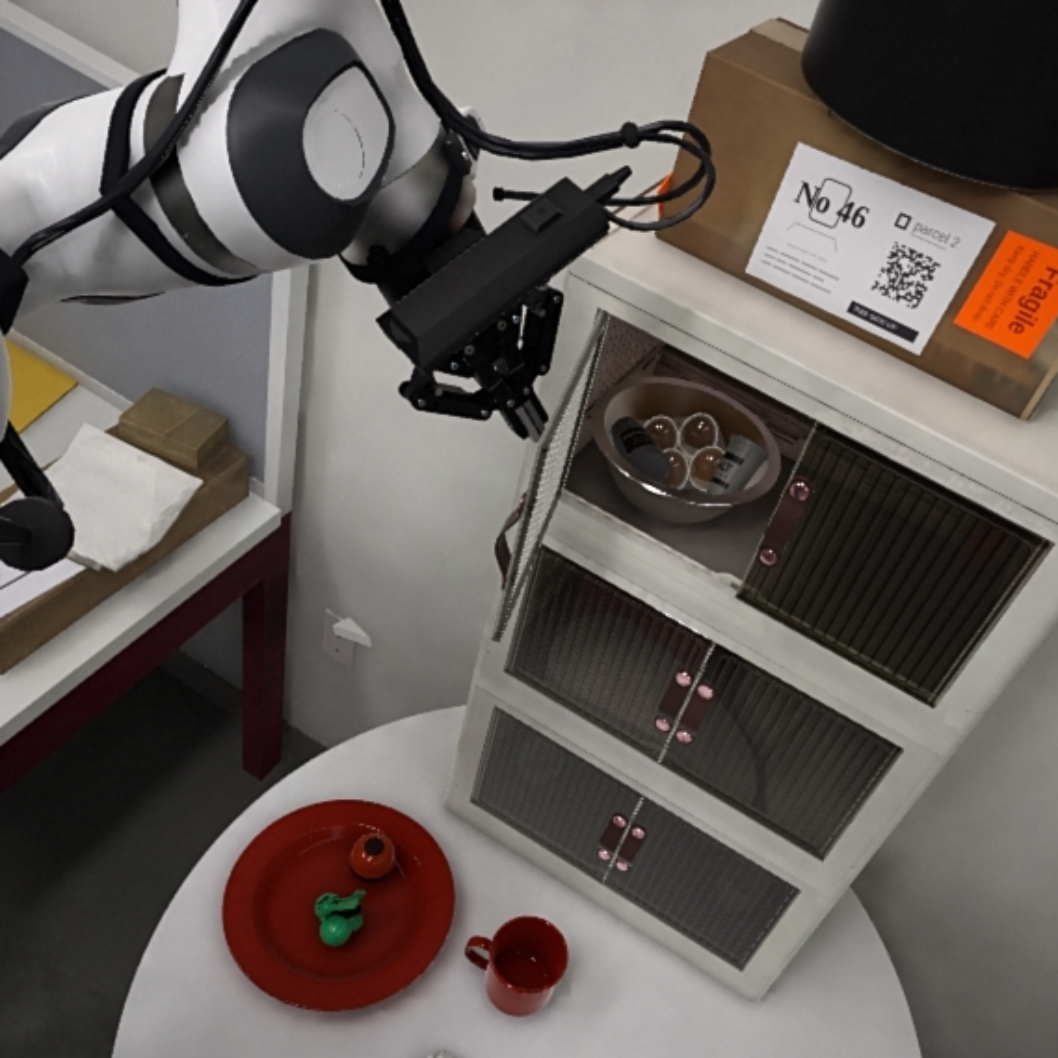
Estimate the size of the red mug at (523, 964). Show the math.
Real span ≈ 10.3 cm
Edges: (485, 983), (566, 943)
Apparent span = √((566 - 485)² + (983 - 943)²) = 90 px
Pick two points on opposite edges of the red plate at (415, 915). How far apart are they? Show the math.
Real span ≈ 25.6 cm
Edges: (256, 987), (419, 824)
Apparent span = √((419 - 256)² + (987 - 824)²) = 231 px
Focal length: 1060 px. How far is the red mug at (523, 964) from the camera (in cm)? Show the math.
Distance = focal length · real span / apparent span = 1060 · 10.3 / 90 = 121.3 cm
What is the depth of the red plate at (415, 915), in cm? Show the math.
Distance = focal length · real span / apparent span = 1060 · 25.6 / 231 = 117.5 cm
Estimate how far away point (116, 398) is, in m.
1.698
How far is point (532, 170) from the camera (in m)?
1.194
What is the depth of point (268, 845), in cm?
125.1
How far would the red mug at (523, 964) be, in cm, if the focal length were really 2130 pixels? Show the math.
Distance = focal length · real span / apparent span = 2130 · 10.3 / 90 = 243.8 cm
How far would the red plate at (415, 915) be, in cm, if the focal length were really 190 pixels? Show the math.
Distance = focal length · real span / apparent span = 190 · 25.6 / 231 = 21.1 cm
